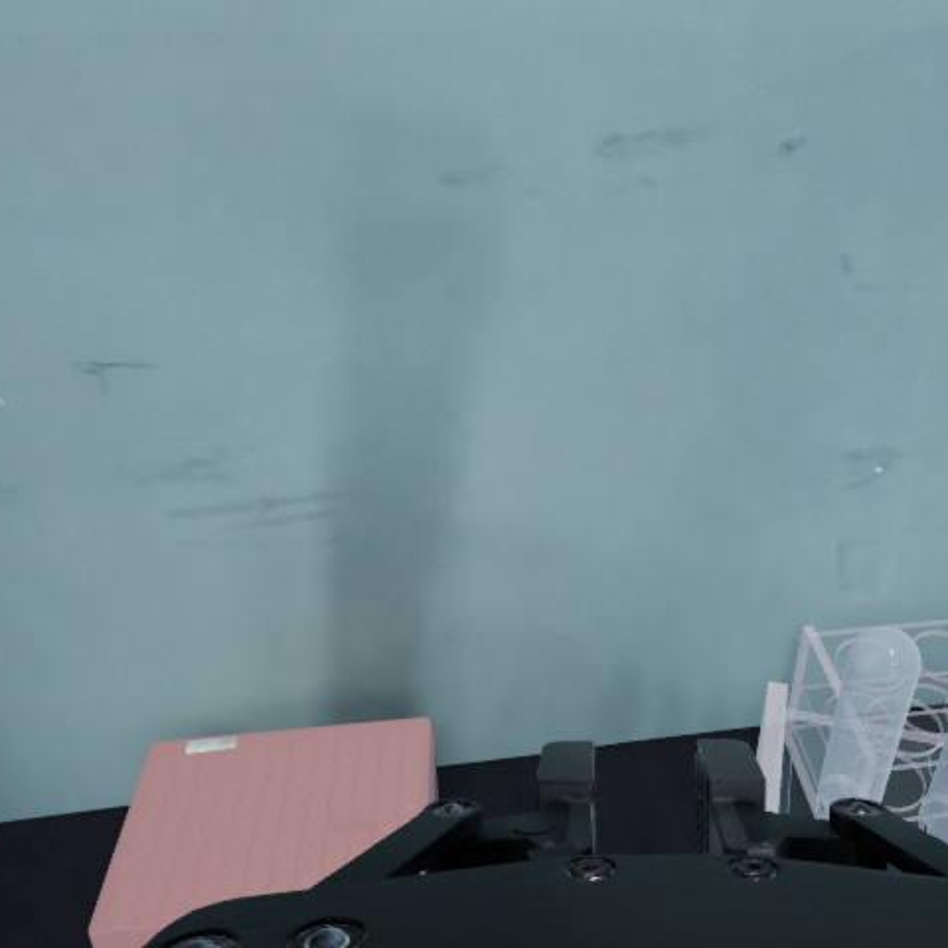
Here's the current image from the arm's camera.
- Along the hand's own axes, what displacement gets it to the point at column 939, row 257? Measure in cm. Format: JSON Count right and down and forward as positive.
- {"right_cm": 11.4, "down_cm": -12.5, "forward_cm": 18.9}
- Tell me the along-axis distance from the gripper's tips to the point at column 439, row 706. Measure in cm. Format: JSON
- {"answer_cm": 27.4}
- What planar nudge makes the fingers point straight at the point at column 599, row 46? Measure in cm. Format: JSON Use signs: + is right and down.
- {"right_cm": -0.8, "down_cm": -17.5}
